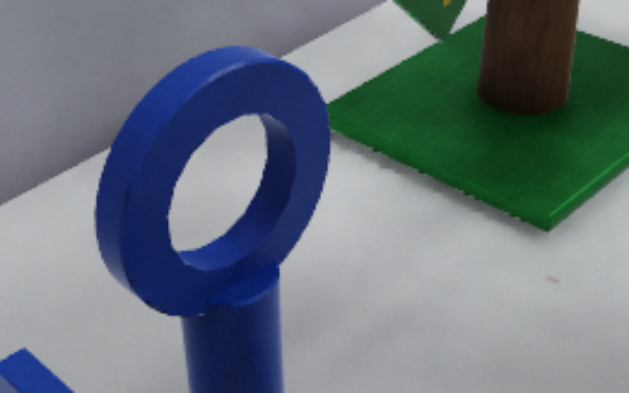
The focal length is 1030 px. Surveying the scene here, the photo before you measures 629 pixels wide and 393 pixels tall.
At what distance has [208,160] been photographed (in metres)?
0.398

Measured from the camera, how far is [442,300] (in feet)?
1.085

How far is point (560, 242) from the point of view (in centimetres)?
35.4

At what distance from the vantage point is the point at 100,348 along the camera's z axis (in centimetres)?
31.4

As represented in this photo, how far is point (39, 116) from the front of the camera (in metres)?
0.387

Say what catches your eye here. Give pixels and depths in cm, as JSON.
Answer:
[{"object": "blue hanging holder", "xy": [225, 333], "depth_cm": 9.6}]

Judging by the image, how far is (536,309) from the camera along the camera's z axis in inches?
12.86
